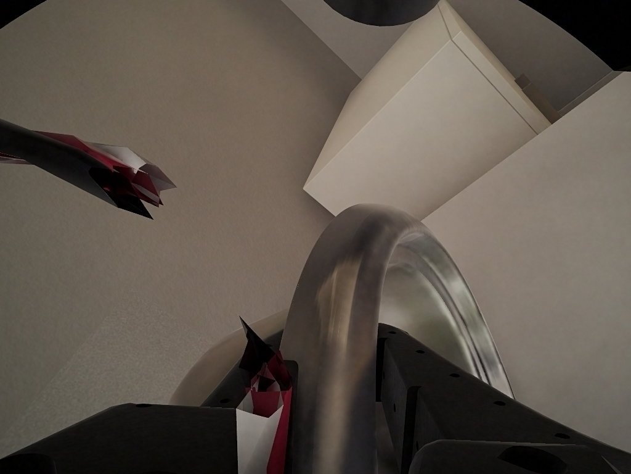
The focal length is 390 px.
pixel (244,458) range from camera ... 1.7 centimetres.
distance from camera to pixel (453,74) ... 70.1 centimetres.
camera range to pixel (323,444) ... 6.3 centimetres.
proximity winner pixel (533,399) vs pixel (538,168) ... Pixel (533,399).
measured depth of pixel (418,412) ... 6.3 centimetres.
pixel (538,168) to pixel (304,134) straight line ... 77.0 centimetres.
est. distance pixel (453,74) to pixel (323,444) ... 75.7 centimetres.
